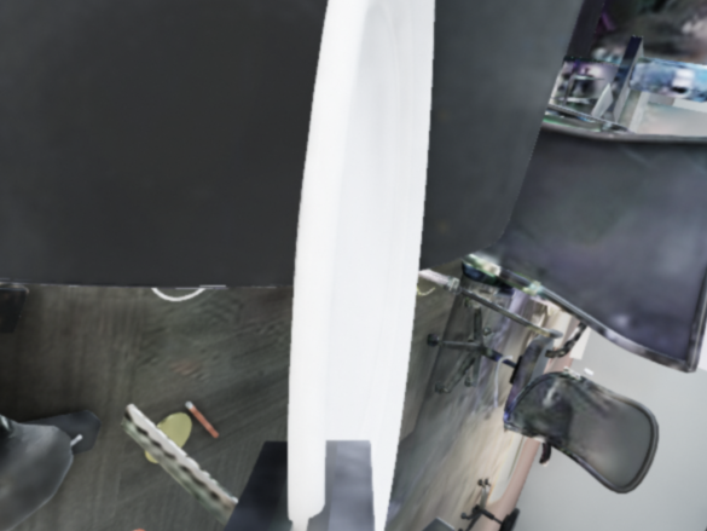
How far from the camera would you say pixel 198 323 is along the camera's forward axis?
1.203 metres

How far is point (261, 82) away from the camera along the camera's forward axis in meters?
0.140

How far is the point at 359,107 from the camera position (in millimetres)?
113

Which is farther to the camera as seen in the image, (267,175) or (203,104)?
(267,175)

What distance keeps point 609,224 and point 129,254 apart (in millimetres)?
1088

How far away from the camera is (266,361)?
4.868ft

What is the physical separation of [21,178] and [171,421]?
1.254 m

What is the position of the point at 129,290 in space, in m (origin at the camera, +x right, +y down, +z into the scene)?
(-0.435, 0.048, 1.013)

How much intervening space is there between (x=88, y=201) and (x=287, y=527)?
87 mm

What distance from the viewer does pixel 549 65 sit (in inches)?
13.04

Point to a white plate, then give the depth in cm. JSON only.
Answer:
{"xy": [337, 293], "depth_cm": 10.9}

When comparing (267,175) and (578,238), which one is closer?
(267,175)

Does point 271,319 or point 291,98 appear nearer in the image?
point 291,98

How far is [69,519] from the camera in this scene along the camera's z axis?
1113 mm

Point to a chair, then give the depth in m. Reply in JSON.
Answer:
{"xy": [619, 267], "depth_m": 1.041}

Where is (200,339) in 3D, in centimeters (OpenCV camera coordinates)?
(-36.0, 17.2, 122.7)

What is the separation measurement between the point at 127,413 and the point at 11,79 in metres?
0.338

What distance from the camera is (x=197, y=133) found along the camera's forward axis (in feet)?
0.426

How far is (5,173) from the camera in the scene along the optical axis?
0.098m
